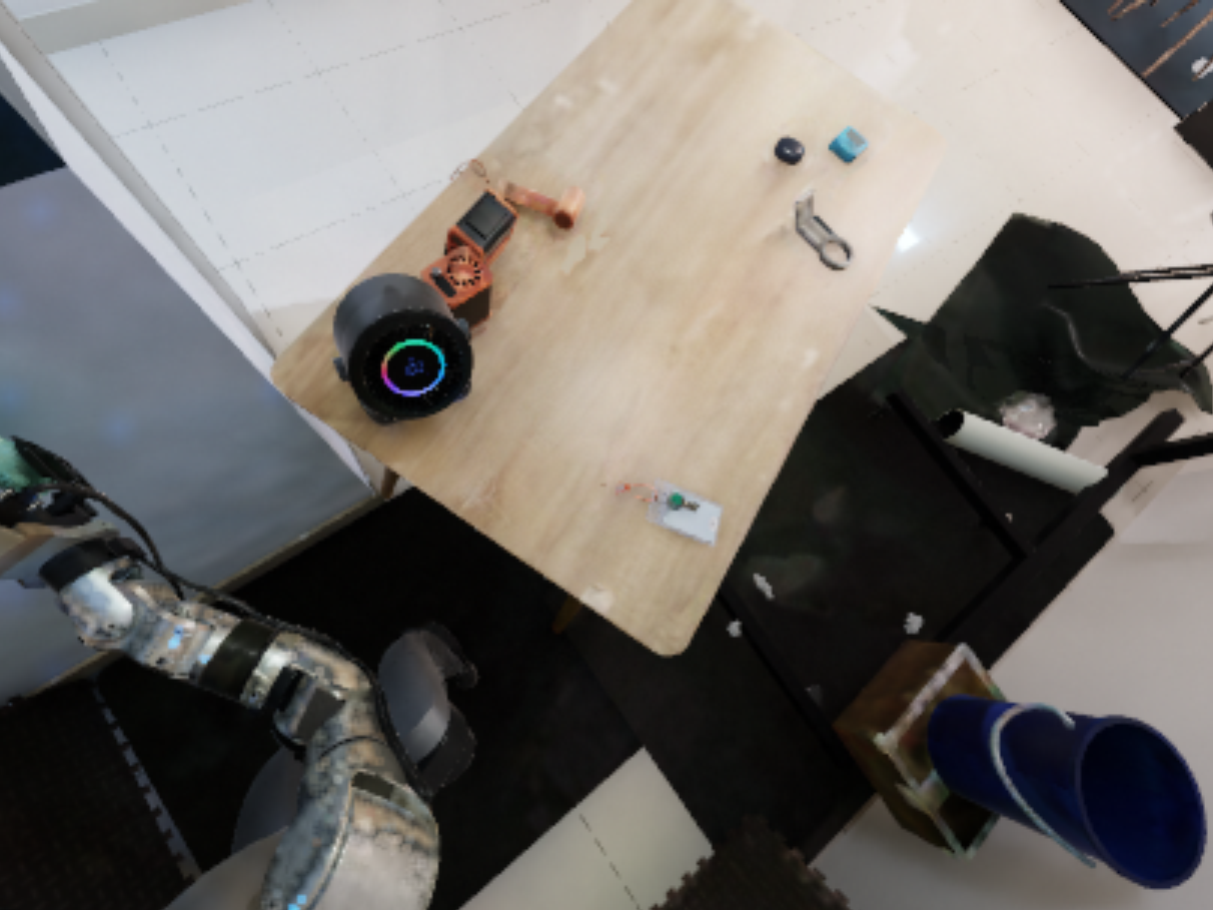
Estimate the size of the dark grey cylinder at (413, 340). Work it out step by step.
Real size ≈ 15.4 cm
Opposite edges: (339, 377), (456, 319)
Apparent size = sqrt((456 - 339)^2 + (377 - 319)^2) = 131 px
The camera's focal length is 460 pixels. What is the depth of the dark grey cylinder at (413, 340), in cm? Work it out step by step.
Depth = focal length * real size / apparent size = 460 * 15.4 / 131 = 54.1 cm
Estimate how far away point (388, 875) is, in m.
0.245
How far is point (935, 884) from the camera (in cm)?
108.1
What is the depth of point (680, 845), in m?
1.256
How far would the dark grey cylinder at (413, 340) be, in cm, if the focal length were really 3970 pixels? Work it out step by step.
Depth = focal length * real size / apparent size = 3970 * 15.4 / 131 = 466.7 cm
